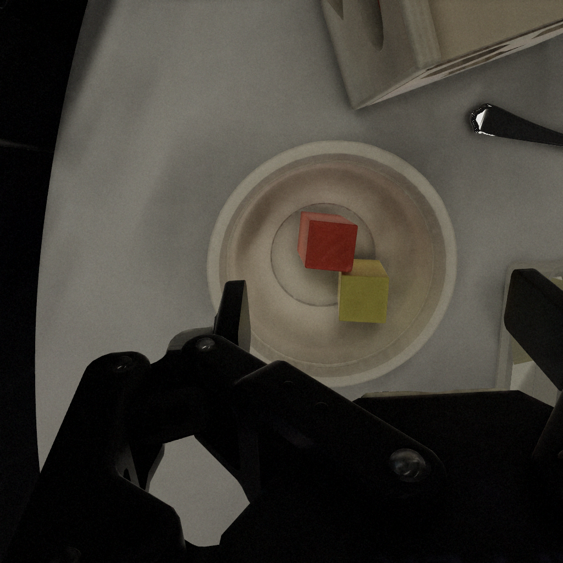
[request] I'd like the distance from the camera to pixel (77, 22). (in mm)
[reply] The depth is 514 mm.
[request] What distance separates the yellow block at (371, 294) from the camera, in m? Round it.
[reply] 0.29 m.
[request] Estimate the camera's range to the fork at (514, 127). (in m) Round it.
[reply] 0.33 m from the camera.
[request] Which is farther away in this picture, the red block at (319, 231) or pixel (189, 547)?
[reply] The farther one is the red block at (319, 231).
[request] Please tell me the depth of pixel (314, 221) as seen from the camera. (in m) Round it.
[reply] Its depth is about 0.28 m.
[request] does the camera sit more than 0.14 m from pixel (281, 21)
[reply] Yes
